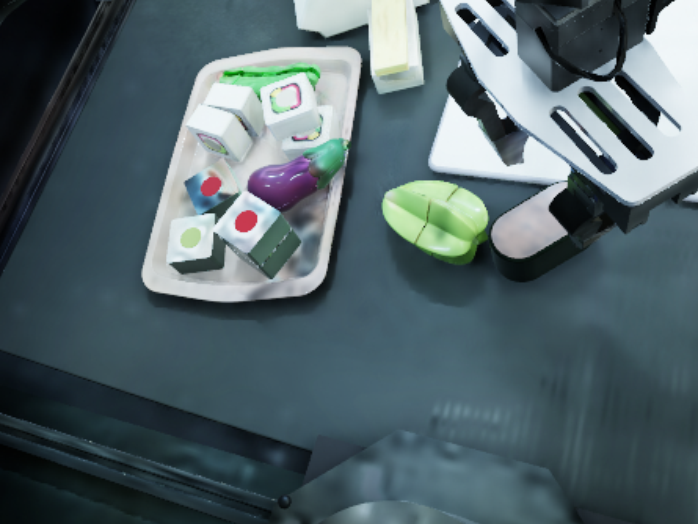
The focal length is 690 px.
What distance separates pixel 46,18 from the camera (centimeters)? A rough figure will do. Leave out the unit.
61
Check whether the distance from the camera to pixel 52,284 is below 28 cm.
no
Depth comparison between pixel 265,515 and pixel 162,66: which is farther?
pixel 162,66
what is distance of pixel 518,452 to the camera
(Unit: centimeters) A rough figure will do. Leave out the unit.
40
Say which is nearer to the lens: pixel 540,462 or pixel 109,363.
pixel 540,462
